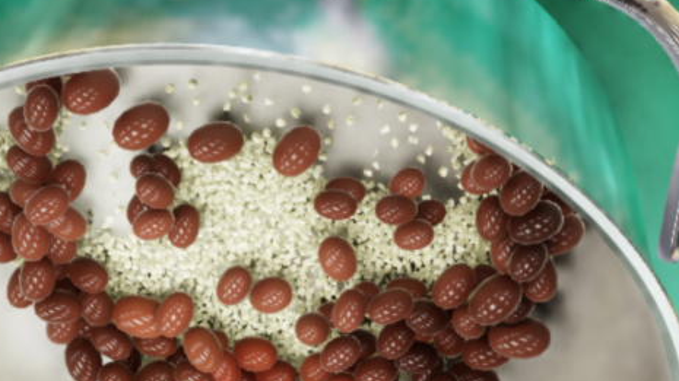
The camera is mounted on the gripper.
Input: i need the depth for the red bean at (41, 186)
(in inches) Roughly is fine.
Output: That's 8 in.
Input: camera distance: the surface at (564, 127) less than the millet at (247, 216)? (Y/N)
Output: Y
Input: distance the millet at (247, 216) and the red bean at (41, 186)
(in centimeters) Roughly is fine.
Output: It comes to 3 cm.
